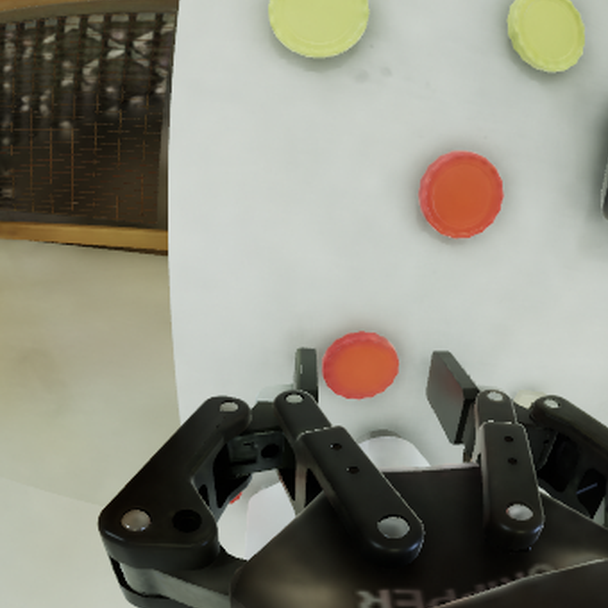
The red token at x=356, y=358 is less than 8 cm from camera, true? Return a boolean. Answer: False
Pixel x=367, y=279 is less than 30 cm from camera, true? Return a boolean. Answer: True
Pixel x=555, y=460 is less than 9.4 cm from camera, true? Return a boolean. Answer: False
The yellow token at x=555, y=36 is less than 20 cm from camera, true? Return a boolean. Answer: True
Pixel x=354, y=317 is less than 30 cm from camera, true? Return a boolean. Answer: True
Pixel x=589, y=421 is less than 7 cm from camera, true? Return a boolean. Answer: False
